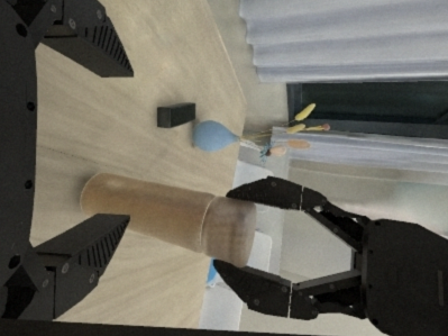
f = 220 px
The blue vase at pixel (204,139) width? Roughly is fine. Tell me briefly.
Looks like 3 inches.
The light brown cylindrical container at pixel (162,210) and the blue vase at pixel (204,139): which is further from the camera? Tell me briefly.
The blue vase is more distant.
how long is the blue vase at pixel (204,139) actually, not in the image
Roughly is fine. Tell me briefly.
5 inches end to end.
